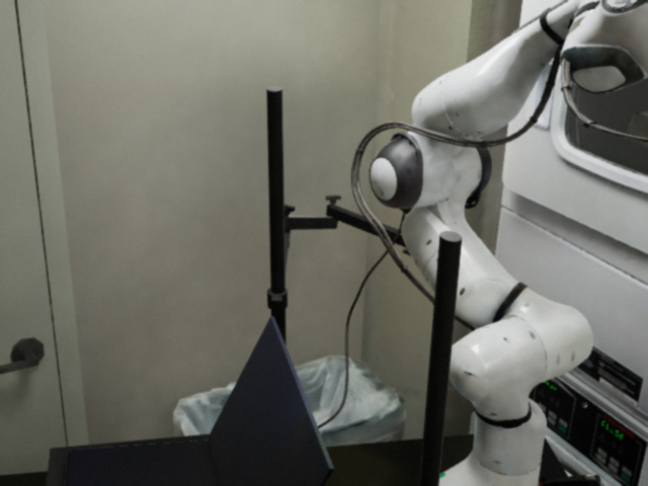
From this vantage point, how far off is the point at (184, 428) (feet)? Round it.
About 8 feet

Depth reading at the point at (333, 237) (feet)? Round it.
About 9 feet

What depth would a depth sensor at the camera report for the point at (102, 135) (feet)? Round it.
About 7 feet

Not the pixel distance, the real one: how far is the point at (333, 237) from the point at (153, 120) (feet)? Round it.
About 2 feet

